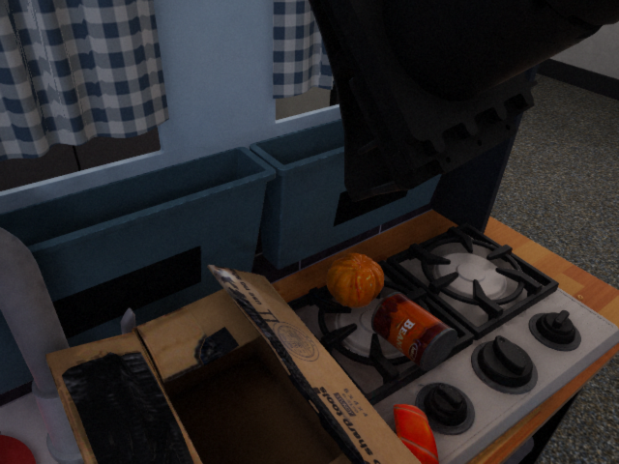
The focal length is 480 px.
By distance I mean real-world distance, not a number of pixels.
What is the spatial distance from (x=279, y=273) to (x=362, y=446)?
0.985 feet

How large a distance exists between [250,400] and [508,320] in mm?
278

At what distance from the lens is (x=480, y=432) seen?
15.88 inches

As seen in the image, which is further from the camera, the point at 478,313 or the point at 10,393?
the point at 478,313

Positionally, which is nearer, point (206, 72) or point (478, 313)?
point (206, 72)

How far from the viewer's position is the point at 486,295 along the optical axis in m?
0.529

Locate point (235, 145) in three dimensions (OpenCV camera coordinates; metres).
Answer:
(-0.065, -0.076, 0.426)

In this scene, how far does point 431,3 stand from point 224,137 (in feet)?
0.928

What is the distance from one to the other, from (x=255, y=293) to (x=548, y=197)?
170.9 centimetres

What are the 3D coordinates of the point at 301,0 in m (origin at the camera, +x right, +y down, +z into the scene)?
(-0.006, -0.181, 0.377)

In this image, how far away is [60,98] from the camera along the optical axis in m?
0.309

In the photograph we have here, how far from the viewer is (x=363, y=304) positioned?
18.69 inches

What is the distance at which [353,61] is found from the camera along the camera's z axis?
0.650ft

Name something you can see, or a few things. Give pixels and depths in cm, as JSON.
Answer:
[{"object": "orange toy pumpkin", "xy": [358, 278], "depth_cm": 46.8}, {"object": "stove knob", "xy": [511, 361], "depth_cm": 43.7}, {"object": "orange can", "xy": [432, 347], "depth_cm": 40.7}]

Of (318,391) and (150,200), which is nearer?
(318,391)

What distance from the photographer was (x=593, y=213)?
5.624 ft

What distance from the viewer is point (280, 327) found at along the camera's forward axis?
0.332 m

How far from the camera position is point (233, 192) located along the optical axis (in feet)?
1.274
